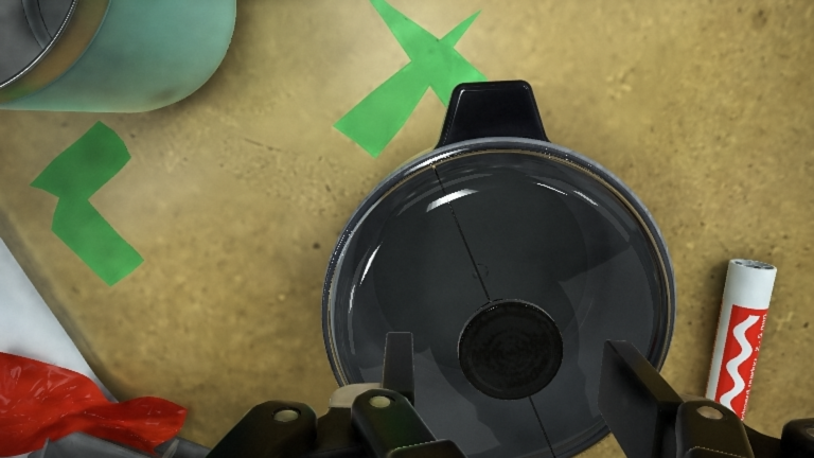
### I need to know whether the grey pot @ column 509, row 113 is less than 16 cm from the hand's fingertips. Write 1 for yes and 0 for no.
1

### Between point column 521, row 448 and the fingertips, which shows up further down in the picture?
point column 521, row 448

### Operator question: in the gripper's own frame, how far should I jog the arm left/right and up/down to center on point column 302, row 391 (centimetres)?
left 7.9, then down 6.2

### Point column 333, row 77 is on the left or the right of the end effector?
left

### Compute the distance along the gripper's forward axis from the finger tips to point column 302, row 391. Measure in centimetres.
9.5

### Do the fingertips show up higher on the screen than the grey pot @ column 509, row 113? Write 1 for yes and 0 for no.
0

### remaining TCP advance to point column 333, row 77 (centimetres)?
9.7

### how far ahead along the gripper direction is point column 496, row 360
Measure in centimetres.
0.5

